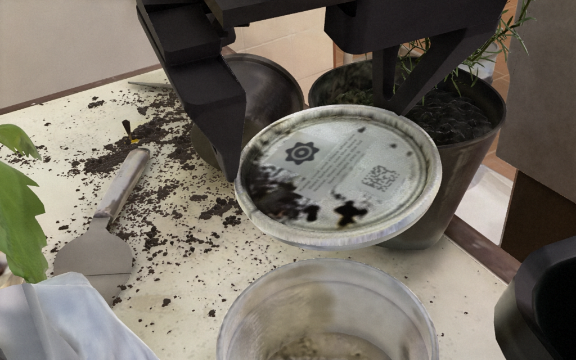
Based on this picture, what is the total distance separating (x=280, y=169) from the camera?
245mm

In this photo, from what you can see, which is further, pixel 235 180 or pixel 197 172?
pixel 197 172

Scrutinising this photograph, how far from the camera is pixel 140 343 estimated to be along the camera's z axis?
7.62 inches

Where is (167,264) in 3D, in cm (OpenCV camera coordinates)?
(-9.4, 6.6, 41.2)

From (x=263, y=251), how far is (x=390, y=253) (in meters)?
0.098

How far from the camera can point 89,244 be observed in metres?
0.413

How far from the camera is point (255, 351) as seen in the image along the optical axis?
0.267 metres

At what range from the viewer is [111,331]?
0.184 meters

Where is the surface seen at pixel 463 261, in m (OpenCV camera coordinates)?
(0.131, 0.061, 0.392)

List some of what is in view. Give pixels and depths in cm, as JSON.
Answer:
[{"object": "silver metal cake server", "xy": [103, 259], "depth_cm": 40.8}, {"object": "white round lid", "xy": [322, 185], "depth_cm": 23.3}, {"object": "green leaf", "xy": [17, 138], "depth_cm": 27.9}]

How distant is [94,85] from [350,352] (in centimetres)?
53.5

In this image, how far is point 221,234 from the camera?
43.5 centimetres

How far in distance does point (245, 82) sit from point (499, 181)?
1646mm

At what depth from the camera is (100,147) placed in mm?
557

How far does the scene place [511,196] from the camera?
0.721m

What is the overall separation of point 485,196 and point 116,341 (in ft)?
5.965

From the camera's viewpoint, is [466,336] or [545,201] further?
[545,201]

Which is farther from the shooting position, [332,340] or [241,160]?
[332,340]
